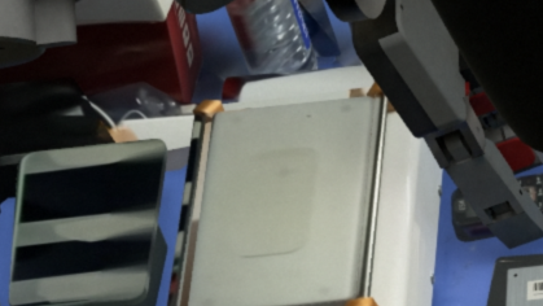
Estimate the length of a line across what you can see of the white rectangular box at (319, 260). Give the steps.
True size ≈ 20.6 cm
Opposite edges: (175, 250), (434, 269)
Size in pixels = √((434 - 175)² + (269 - 250)²) = 260 px
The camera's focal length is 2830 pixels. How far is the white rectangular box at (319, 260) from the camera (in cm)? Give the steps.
Distance = focal length × true size / size in pixels = 2830 × 20.6 / 260 = 224.2 cm
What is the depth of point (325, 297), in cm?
212.7
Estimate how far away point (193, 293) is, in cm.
216.3
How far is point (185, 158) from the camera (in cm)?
244.2
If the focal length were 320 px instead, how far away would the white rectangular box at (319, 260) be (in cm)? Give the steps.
Distance = focal length × true size / size in pixels = 320 × 20.6 / 260 = 25.4 cm
